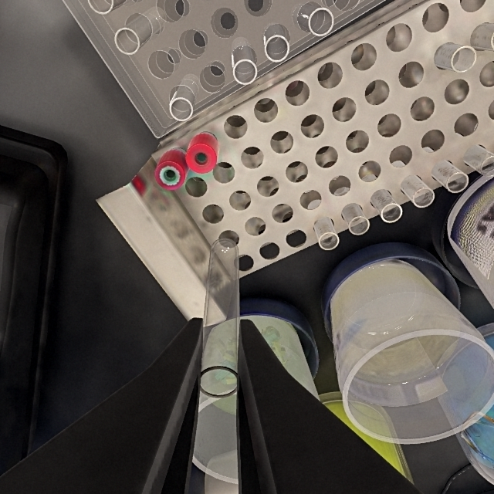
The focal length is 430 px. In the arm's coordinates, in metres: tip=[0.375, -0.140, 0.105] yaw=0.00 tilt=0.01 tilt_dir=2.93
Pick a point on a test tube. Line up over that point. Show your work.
Test tube: at (473, 156)
Going straight down, the gripper lands at: (234, 141)
Error right in the picture ≈ 0.130 m
Error up in the picture ≈ 0.018 m (as if seen from straight overhead; perspective puts the point's pixel below the landing spot)
Picture right, in the arm's axes = (cos(yaw), sin(yaw)) = (cos(0.00), sin(0.00)) = (1.000, 0.000)
Picture up, in the arm's axes = (-sin(yaw), cos(yaw)) = (0.000, 1.000)
Move = error right × picture right + error up × picture up = 0.130 × (1.000, 0.000) + 0.018 × (0.000, 1.000) = (0.130, 0.018) m
Target = tip + move = (0.375, -0.140) + (0.130, 0.018) = (0.505, -0.122) m
Length of the move = √(0.130² + 0.018²) = 0.131 m
Lined up to begin with (within 0.02 m)? 0.131 ≥ 0.02, so no
